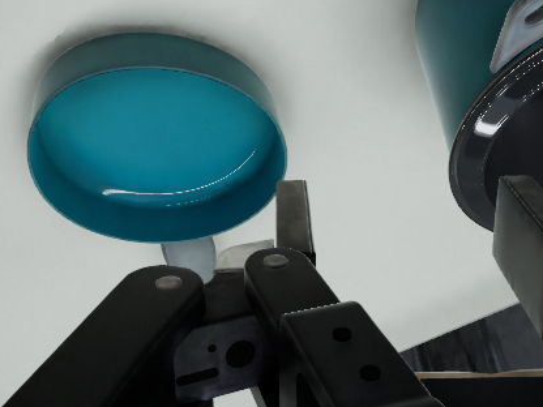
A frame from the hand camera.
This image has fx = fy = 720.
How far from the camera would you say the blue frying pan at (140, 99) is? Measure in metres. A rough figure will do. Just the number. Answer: 0.33
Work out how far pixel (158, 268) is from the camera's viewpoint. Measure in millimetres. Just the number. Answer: 123
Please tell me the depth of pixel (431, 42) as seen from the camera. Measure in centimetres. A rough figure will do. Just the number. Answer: 28
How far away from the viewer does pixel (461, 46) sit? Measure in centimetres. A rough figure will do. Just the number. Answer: 25
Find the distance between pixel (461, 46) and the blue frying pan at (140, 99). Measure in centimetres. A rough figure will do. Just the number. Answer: 15
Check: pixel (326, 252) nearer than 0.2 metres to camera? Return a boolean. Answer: false
